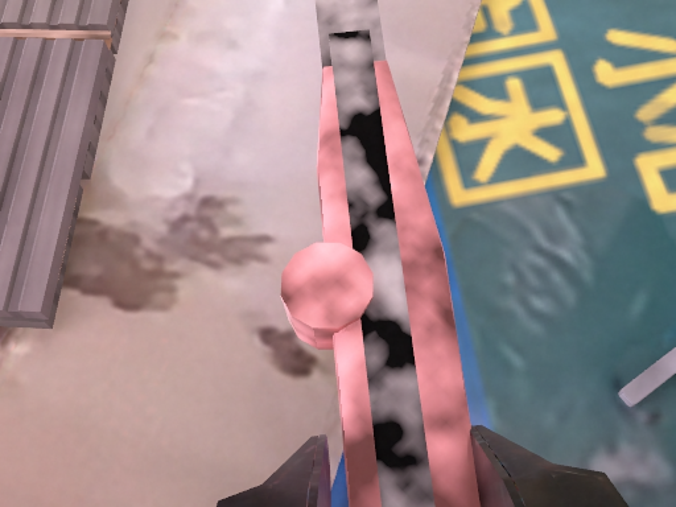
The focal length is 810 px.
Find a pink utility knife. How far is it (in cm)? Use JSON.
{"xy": [378, 329], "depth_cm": 13.4}
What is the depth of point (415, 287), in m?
0.14
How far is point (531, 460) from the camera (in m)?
0.11
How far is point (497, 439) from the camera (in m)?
0.12
